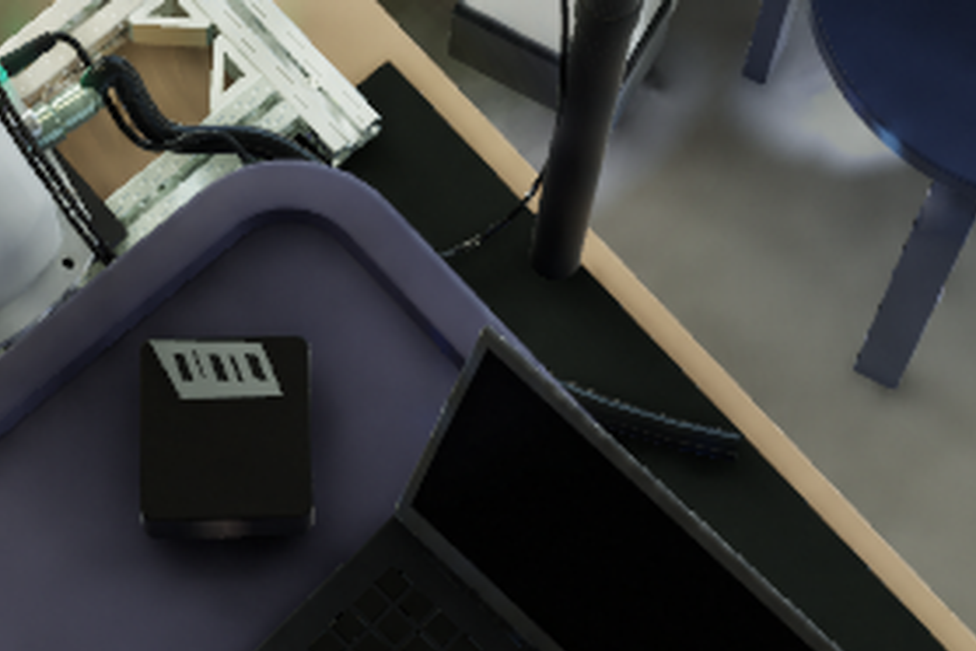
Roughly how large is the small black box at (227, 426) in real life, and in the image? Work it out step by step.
Real size ≈ 11.5 cm
Endpoints: (227, 336), (227, 535)
Apparent size = 535 − 336 = 199 px
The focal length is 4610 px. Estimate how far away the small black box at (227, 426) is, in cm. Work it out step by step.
Distance = focal length × real size ÷ apparent size = 4610 × 11.5 ÷ 199 = 266.4 cm
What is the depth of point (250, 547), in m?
2.65
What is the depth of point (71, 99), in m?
2.85
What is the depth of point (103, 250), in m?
2.88
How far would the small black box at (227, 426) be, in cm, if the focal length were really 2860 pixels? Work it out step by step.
Distance = focal length × real size ÷ apparent size = 2860 × 11.5 ÷ 199 = 165.3 cm
